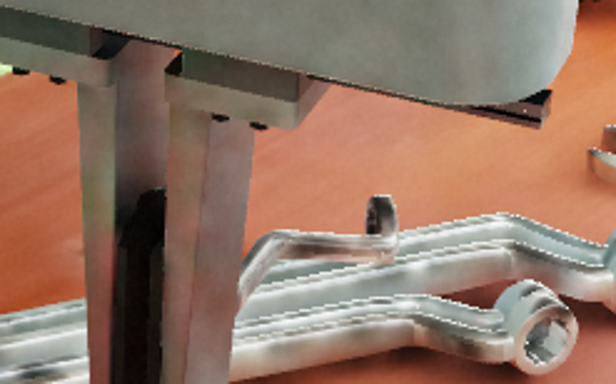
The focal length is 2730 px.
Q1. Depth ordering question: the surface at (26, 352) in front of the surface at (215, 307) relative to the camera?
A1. no

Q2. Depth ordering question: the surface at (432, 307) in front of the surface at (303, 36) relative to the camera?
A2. no

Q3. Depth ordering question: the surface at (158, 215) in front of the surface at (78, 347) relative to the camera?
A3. yes

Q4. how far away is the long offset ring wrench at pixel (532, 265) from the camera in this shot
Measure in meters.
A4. around 0.713 meters

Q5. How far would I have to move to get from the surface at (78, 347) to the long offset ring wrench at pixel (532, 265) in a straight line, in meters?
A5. around 0.126 meters

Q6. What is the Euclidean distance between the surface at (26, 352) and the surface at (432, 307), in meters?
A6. around 0.107 meters

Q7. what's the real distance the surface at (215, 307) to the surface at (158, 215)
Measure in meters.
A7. around 0.023 meters

